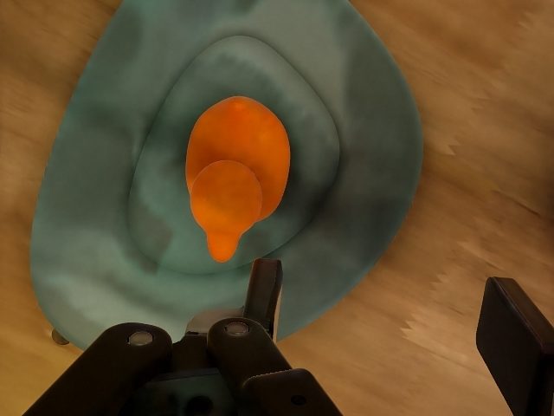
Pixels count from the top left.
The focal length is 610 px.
Please give distance of the spot at 90,82 from the orange duck toy located at 224,140.
[A] 3.9 inches
[B] 7.5 inches
[C] 14.4 inches
[D] 2.0 inches
[D]
The spot at 351,126 is how far from the spot at 260,109?
[A] 0.6 inches
[B] 1.4 inches
[C] 2.2 inches
[D] 0.9 inches
[B]
Camera distance of the orange duck toy located at 224,140?
[A] 8.2 inches
[B] 3.2 inches
[C] 5.2 inches
[D] 13.0 inches
[A]
